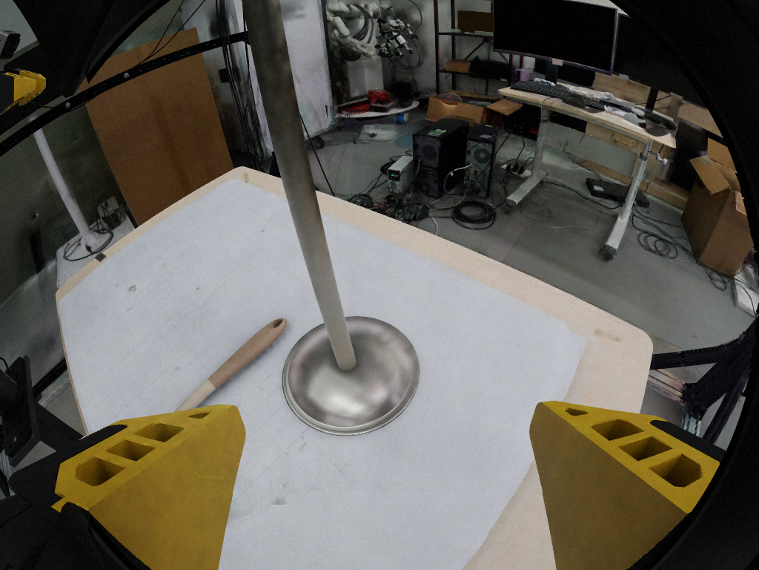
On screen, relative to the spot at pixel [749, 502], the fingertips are higher.
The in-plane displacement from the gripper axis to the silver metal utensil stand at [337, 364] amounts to 5.0 centimeters to the left and 13.6 centimeters down.
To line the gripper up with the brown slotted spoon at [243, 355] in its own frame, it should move 16.0 centimeters to the left and 13.9 centimeters down.
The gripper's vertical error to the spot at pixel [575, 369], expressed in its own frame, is 14.4 centimeters down.
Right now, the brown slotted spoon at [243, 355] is 30.9 centimeters from the gripper tips.
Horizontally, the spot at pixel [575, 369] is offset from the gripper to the right.
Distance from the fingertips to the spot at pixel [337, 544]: 22.6 centimeters.
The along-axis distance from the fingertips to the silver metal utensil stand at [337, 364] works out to 21.4 centimeters.
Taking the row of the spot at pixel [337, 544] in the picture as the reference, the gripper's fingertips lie above it.
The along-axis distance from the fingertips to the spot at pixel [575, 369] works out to 20.5 centimeters.
